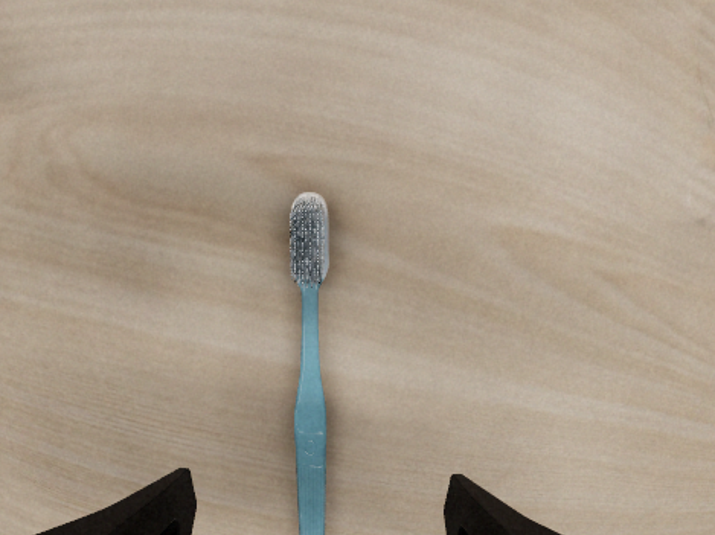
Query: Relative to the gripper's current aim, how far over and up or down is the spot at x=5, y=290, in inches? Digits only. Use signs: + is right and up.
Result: [-5.3, +1.7]
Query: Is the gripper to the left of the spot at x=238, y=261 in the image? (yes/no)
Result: No
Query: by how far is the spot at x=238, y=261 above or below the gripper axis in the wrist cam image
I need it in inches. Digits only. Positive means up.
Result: +2.0
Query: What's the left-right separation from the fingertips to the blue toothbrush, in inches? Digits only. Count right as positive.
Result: -0.2
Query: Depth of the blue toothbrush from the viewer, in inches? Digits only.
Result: 6.3
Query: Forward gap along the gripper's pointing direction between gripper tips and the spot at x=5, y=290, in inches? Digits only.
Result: 2.2
